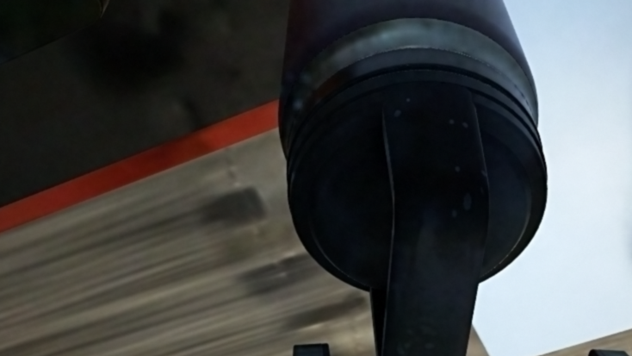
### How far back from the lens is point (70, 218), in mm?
1480 mm

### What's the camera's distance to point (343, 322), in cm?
162.6 cm

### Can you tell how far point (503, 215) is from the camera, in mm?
226 mm

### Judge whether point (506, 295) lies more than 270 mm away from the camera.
Yes

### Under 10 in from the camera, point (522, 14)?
No

